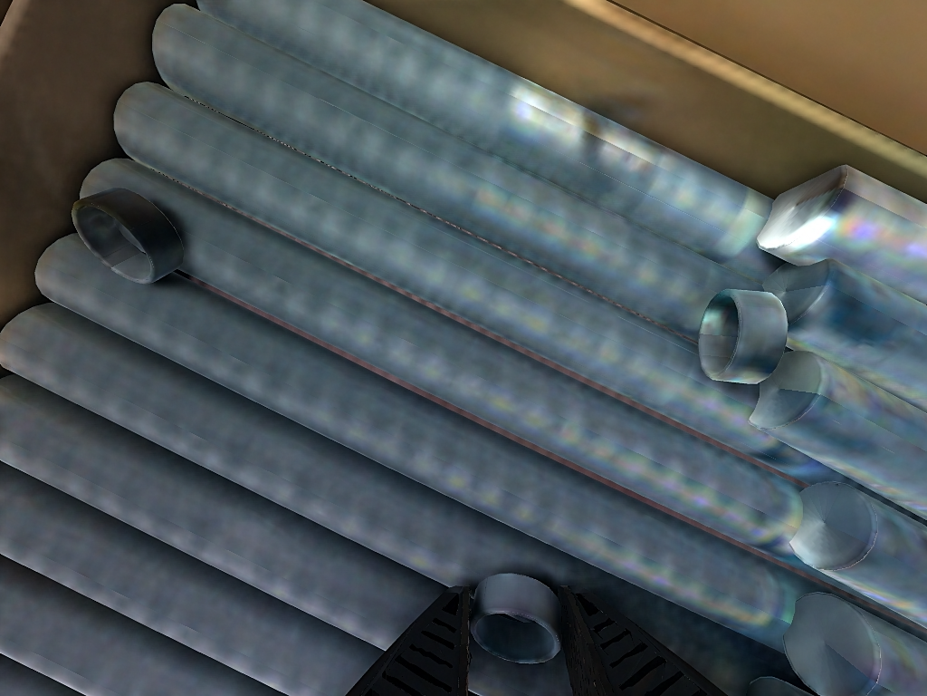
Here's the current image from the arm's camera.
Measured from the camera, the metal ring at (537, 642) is 8 cm away.
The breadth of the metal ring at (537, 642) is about 2 cm.
